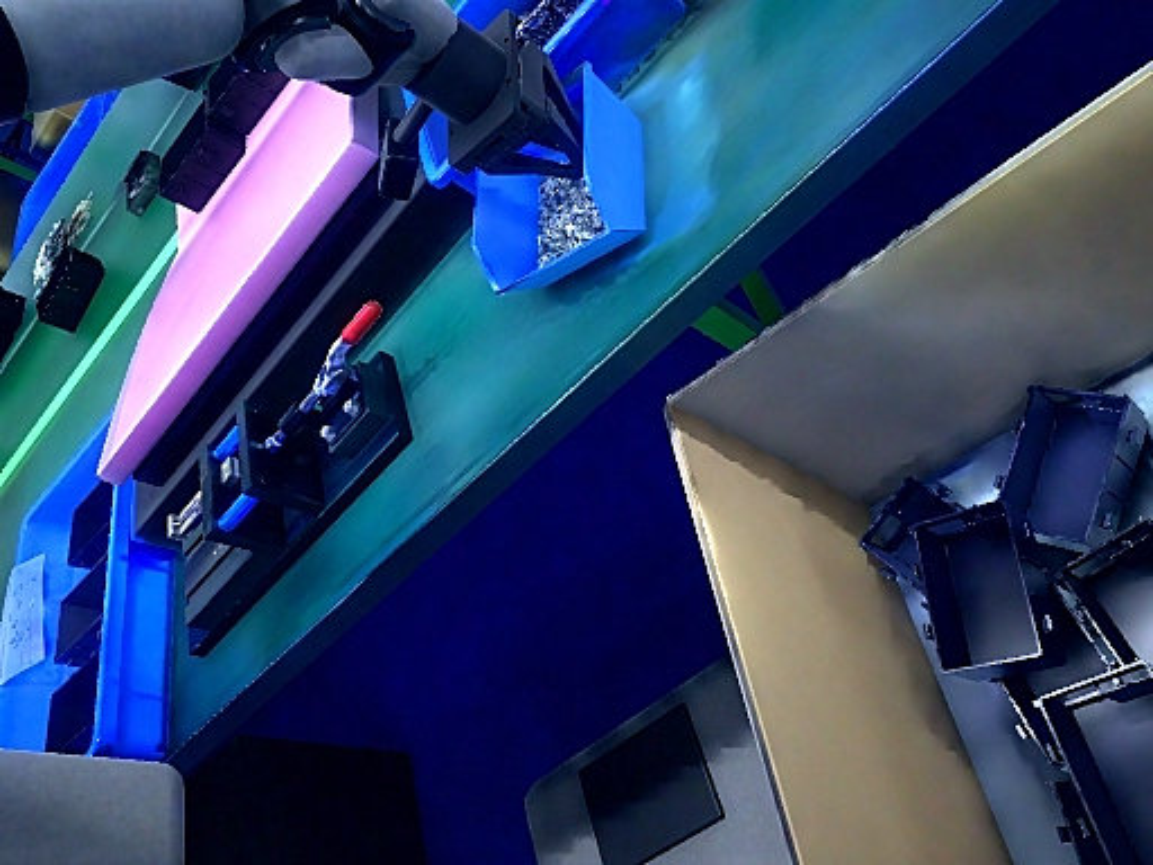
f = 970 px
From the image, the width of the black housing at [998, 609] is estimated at 9.1 cm.
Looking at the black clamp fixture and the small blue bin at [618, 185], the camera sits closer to the small blue bin.
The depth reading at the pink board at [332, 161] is 79.7 cm.
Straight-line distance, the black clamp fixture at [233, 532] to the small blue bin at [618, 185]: 45.1 cm.
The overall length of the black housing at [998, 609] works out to 13.2 cm.
